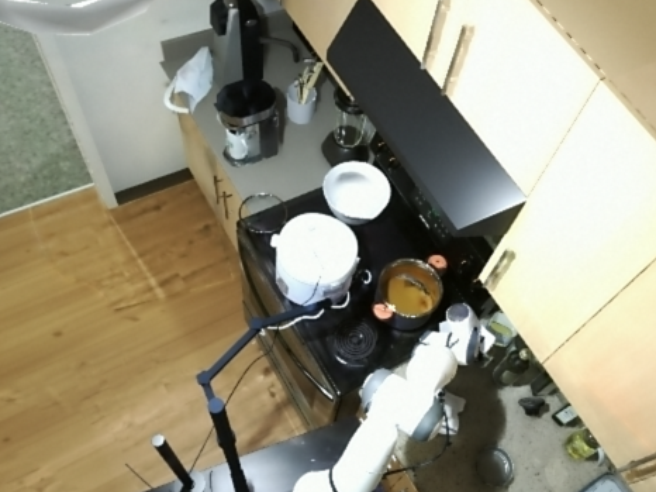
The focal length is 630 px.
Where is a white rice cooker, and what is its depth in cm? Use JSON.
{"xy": [335, 257], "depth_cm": 202.8}
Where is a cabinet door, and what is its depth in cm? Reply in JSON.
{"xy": [551, 277], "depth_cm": 148.7}
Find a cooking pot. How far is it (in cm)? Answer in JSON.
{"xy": [376, 309], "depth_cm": 208.7}
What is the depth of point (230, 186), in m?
2.67
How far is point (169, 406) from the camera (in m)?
2.83
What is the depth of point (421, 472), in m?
2.06
